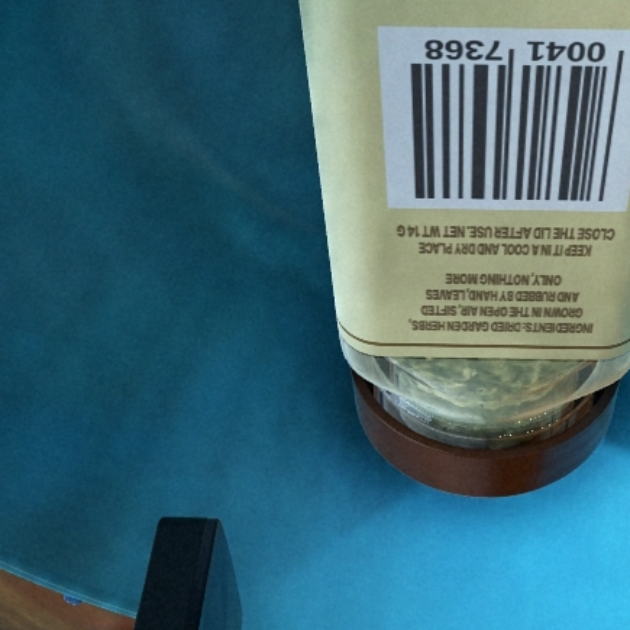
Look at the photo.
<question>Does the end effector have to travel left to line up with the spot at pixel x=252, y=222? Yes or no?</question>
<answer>Yes</answer>
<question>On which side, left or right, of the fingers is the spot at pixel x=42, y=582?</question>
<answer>left</answer>
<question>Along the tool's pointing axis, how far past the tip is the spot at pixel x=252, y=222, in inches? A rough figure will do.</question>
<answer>3</answer>
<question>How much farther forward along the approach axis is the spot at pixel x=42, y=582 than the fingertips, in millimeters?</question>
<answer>14</answer>
